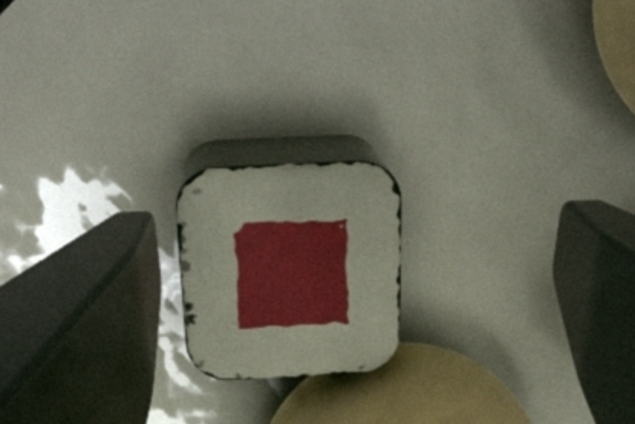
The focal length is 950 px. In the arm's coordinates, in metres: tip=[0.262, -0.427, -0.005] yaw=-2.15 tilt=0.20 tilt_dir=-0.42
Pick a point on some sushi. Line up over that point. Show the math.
Sushi: pixel (300, 300)
Where the gripper would land: (338, 118)
Offset right in the picture ~ -0.007 m
Offset up in the picture ~ -0.029 m
Picture right, in the arm's axes = (cos(yaw), sin(yaw)) = (cos(-2.15), sin(-2.15)) = (-0.547, -0.837)
Picture up, in the arm's axes = (-sin(yaw), cos(yaw)) = (0.837, -0.547)
Move = offset right * picture right + offset up * picture up = -0.007 * (-0.547, -0.837) + (-0.029) * (0.837, -0.547) = (-0.020, 0.022) m
New position = tip + move = (0.262, -0.427) + (-0.020, 0.022) = (0.242, -0.405) m
Distance to move = sqrt((-0.020)**2 + 0.022**2) = 0.030 m
Already lined up (within 0.02 m)? 0.030 >= 0.02, so no
